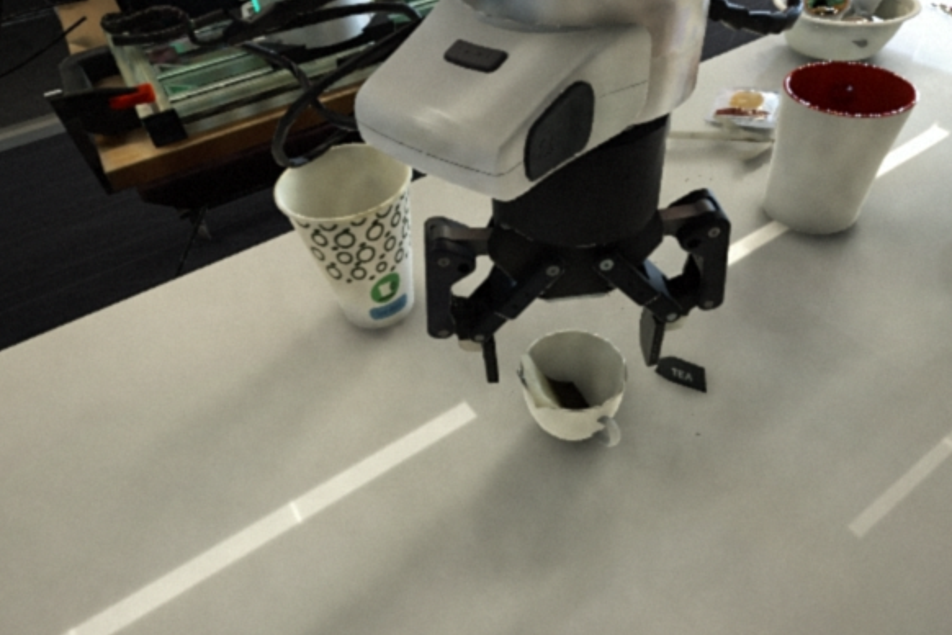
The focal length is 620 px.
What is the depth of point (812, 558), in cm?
31.9
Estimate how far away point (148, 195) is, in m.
0.738
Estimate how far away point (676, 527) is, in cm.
33.6
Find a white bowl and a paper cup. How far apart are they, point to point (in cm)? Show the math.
White bowl: pixel (808, 35), depth ≈ 69.9 cm
Paper cup: pixel (373, 257), depth ≈ 40.0 cm
Gap across the image ≈ 51.3 cm
Depth gap = 69.9 - 40.0 = 29.9 cm
Total distance = √(gap across the image² + depth gap²) = √(51.3² + 29.9²) = 59.4 cm
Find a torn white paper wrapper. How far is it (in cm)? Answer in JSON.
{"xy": [736, 133], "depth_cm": 59.0}
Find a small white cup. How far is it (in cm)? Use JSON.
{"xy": [566, 355], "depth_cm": 38.6}
